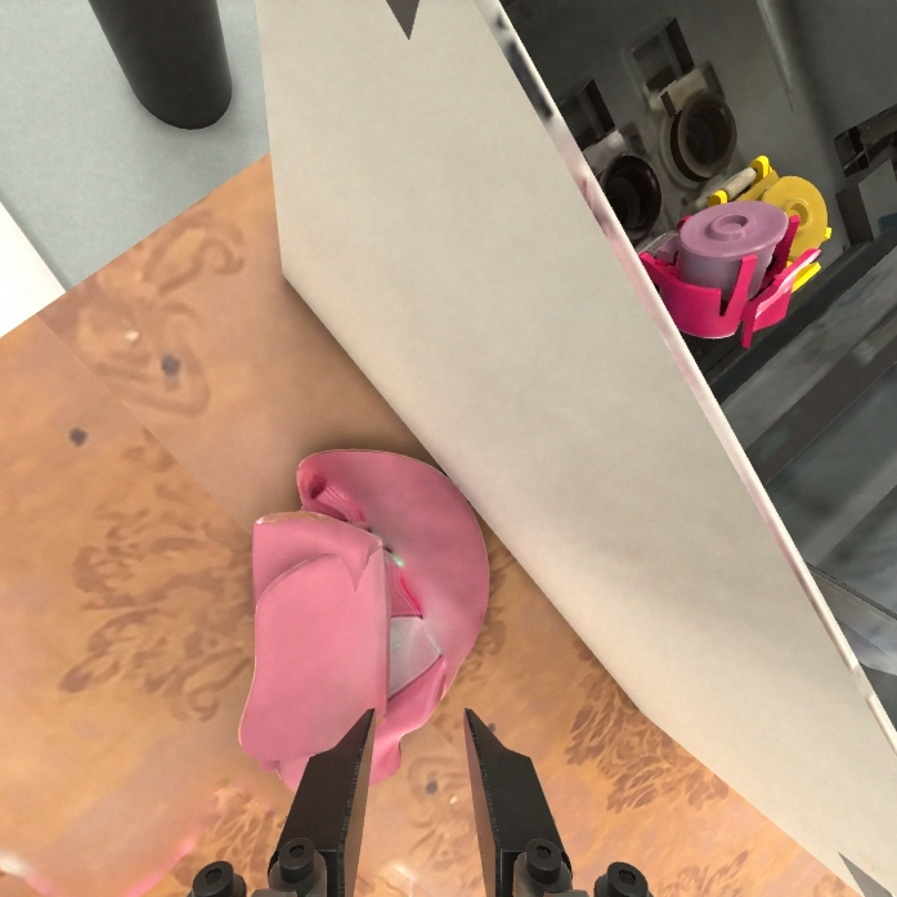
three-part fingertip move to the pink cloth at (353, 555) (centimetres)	left: 3, up: 4 and forward: 4
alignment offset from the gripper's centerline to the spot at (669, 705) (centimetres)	right: 13 and down: 5
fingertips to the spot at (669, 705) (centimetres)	16
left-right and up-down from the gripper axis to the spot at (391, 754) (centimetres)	left: 2 and down: 8
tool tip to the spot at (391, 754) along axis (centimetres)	9
